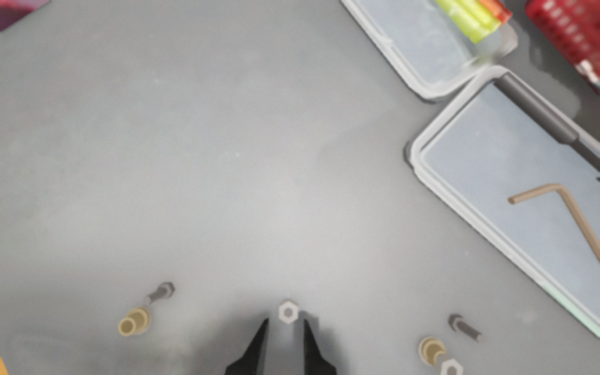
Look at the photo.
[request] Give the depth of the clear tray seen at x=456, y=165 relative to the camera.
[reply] 146 millimeters.
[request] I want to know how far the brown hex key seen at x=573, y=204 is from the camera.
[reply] 138 millimeters.
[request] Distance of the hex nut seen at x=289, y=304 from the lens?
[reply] 131 millimeters.
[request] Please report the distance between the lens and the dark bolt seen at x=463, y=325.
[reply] 126 millimeters.
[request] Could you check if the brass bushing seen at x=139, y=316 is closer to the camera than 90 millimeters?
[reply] No.
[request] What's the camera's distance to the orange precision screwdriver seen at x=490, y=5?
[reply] 153 millimeters.
